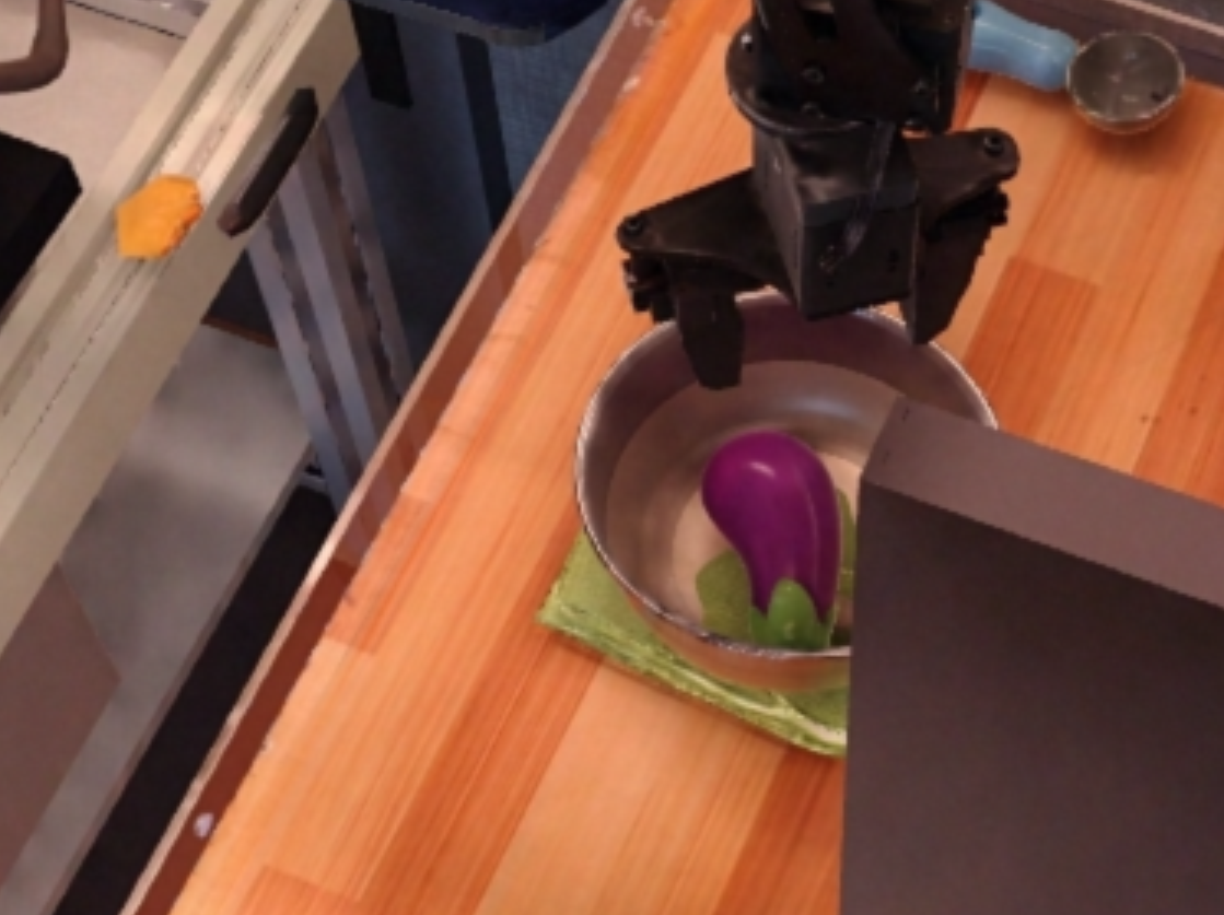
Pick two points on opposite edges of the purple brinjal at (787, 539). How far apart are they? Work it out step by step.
Physical size ≈ 3.1 cm
Edges: (740, 557), (843, 519)
Size in the image = √((843 − 740)² + (557 − 519)²) = 110 px
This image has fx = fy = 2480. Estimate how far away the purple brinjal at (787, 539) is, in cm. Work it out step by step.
Distance from the camera = focal length × physical size ÷ size in the image = 2480 × 3.1 ÷ 110 = 69.9 cm
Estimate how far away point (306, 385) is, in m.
1.09
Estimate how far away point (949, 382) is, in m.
0.69
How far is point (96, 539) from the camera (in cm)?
112.4
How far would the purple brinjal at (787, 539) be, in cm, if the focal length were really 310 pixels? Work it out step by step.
Distance from the camera = focal length × physical size ÷ size in the image = 310 × 3.1 ÷ 110 = 8.7 cm
